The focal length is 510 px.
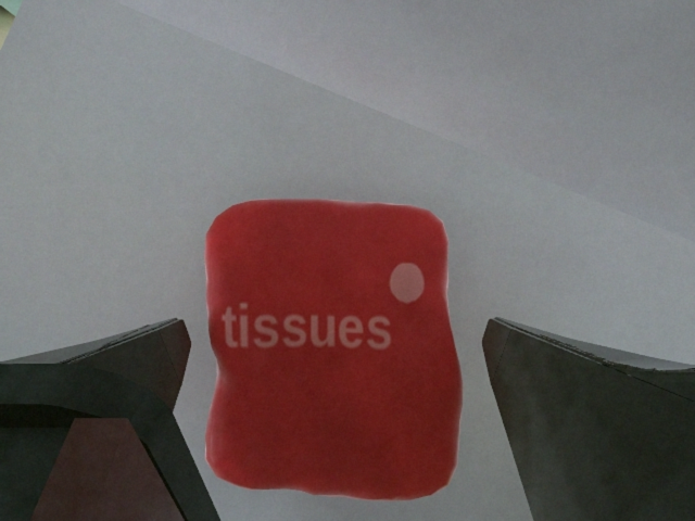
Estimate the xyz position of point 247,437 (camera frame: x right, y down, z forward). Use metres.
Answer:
(-0.027, 0.047, 0.136)

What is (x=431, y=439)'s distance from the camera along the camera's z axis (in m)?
0.137

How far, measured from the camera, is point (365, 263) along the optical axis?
13.9 centimetres

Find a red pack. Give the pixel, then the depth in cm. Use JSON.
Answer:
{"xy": [369, 307], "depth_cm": 13.8}

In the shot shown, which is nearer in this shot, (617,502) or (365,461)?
(617,502)

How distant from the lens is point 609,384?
0.083 metres

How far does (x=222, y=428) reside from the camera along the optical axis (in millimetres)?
139

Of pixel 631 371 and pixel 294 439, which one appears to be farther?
pixel 294 439

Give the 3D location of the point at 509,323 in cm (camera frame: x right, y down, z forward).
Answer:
(4.2, 1.6, 13.1)

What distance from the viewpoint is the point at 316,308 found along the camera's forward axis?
139 mm

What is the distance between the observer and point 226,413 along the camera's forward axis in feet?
0.458

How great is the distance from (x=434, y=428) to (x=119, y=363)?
8.1 centimetres

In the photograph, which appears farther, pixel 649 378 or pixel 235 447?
pixel 235 447

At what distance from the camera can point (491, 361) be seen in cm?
14.2

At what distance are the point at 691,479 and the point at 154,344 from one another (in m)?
0.108

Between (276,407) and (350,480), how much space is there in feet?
0.090

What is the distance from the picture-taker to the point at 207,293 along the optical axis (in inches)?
5.52
